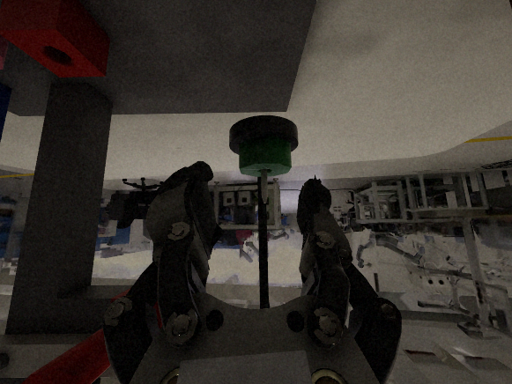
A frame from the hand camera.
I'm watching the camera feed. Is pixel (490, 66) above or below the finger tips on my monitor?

Above.

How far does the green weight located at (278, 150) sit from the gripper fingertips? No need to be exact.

3 cm.

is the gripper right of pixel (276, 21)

No.

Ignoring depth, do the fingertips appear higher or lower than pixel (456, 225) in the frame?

Higher.

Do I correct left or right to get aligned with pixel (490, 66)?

Right.

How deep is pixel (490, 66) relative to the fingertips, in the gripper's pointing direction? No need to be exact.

11 cm.

